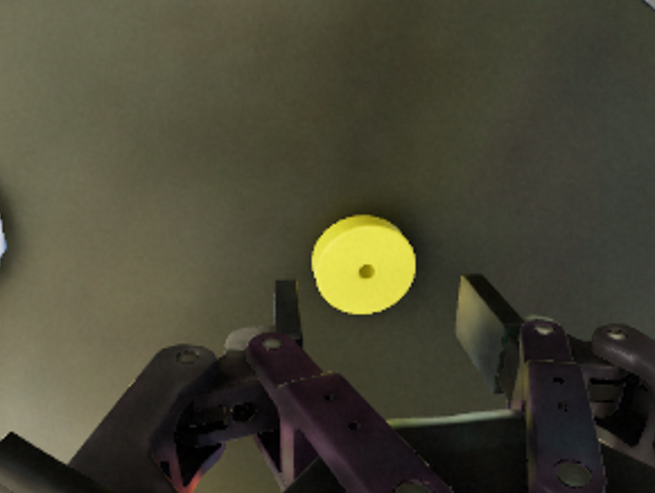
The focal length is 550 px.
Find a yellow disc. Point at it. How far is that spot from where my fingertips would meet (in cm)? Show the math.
Where the fingertips would meet: pixel (380, 300), depth ≈ 17.2 cm
Yellow disc: pixel (357, 258), depth ≈ 19.1 cm
Forward = object depth − fingertip depth = 19.1 − 17.2 = 1.9 cm
Right of the fingertips ≈ -0.5 cm
Down from the fingertips ≈ -1.2 cm
Straight-line distance = √(forward² + right² + down²) = √(1.9² + (-0.5)² + (-1.2)²) = 2.3 cm
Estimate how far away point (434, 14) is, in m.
0.169
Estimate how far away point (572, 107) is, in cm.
18.2
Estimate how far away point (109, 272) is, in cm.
20.7
